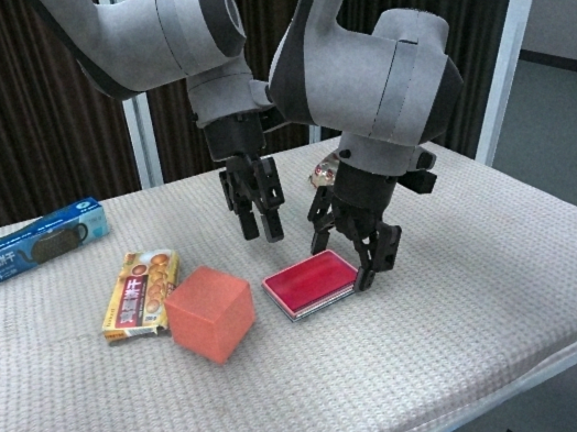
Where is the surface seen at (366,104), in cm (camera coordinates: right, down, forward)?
(7.1, -10.2, 41.2)

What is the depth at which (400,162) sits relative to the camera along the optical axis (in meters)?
0.528

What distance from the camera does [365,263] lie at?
22.46 inches

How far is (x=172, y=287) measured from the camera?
602 mm

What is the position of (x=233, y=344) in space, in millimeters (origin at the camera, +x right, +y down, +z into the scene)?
(-64, 151, 524)

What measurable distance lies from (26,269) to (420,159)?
1.923ft

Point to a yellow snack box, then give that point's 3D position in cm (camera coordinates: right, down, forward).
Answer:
[126,312], at (-20.6, 12.3, 55.5)

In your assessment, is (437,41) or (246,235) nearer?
(437,41)

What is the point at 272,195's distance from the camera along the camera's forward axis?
56.0cm

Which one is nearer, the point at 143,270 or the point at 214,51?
the point at 214,51

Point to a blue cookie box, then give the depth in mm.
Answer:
(55, 230), 663 mm

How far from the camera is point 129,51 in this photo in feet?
1.457

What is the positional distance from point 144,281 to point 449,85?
1.452 feet

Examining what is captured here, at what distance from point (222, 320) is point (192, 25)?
31.1cm

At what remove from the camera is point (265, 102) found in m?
0.565

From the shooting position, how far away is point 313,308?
22.27 inches

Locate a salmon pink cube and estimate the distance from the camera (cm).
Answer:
(221, 299), 49.8 cm

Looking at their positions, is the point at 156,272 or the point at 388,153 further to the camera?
the point at 156,272

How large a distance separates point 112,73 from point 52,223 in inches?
12.68

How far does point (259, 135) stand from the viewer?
563mm
